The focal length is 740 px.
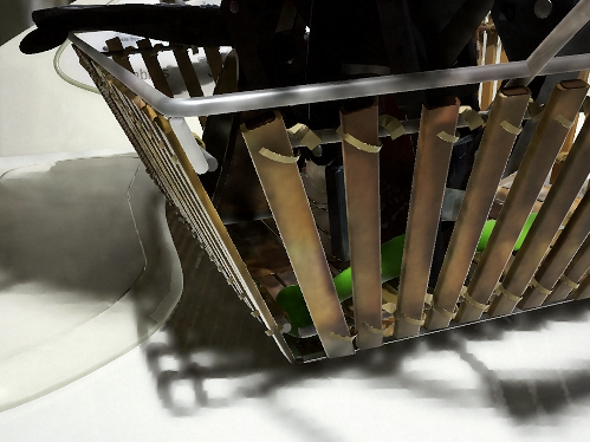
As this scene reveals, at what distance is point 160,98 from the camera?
0.509 feet

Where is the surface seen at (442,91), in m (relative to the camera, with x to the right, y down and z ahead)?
(0.046, -0.040, 0.231)

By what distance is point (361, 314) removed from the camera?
0.226 m

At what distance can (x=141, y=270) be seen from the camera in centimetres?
30.1

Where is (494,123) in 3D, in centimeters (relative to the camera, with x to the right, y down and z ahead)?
(4.9, -2.4, 18.2)

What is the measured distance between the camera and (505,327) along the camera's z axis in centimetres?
25.6

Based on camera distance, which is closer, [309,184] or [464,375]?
[464,375]

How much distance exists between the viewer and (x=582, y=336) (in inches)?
9.74

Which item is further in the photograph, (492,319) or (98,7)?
(98,7)

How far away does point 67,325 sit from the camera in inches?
10.05

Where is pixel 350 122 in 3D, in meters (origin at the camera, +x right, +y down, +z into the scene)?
(0.013, -0.022, 0.167)

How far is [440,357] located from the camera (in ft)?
0.787

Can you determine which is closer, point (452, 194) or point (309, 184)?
point (452, 194)

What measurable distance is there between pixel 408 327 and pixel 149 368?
8.6cm

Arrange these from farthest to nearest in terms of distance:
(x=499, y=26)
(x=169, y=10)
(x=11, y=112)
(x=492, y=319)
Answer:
(x=11, y=112)
(x=169, y=10)
(x=492, y=319)
(x=499, y=26)

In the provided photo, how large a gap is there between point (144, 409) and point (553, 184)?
0.448ft

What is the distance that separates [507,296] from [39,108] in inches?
17.32

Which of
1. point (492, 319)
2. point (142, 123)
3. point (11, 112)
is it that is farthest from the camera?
point (11, 112)

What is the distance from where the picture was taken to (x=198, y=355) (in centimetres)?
25.1

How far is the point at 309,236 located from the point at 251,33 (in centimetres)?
11.0

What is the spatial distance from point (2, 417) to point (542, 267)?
175 millimetres

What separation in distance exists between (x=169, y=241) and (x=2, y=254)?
7.3 centimetres

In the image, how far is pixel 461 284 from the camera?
0.233 meters
